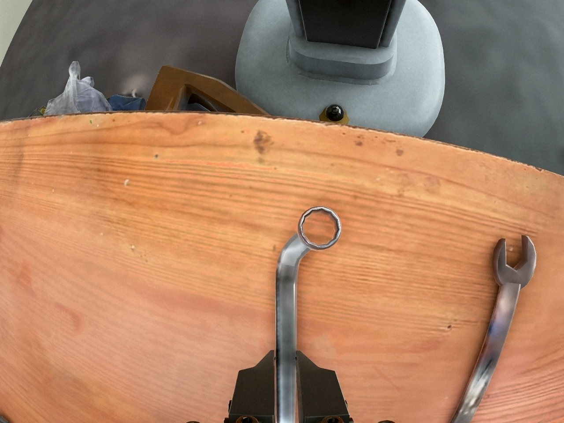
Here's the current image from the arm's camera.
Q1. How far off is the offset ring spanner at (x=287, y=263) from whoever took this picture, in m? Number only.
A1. 0.121

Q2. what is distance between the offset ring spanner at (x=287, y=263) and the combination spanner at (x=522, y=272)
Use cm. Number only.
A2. 12.4

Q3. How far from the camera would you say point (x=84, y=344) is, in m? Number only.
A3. 0.155

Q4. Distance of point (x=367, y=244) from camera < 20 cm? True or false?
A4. True

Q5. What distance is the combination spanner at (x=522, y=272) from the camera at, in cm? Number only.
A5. 11.3

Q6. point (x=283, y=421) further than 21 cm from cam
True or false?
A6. False

